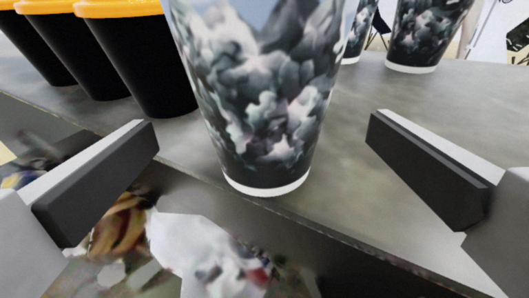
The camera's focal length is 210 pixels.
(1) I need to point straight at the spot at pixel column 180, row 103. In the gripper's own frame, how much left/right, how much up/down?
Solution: left 73 mm; down 23 mm
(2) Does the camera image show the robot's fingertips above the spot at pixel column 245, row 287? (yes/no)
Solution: yes
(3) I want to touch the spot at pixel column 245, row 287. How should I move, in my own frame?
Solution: left 25 mm; down 299 mm; forward 105 mm
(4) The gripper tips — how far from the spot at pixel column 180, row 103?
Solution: 139 mm
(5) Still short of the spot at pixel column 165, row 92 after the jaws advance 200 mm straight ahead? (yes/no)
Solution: no
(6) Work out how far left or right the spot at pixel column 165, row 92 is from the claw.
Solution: left 81 mm
